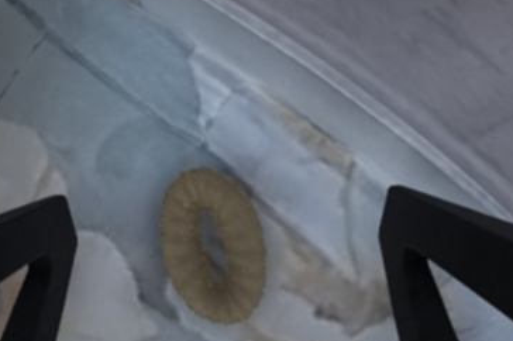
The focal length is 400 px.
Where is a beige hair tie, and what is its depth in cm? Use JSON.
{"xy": [188, 281], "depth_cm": 10.9}
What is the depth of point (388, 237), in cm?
8.2
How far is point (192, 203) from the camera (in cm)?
11.3
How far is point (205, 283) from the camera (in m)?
0.110
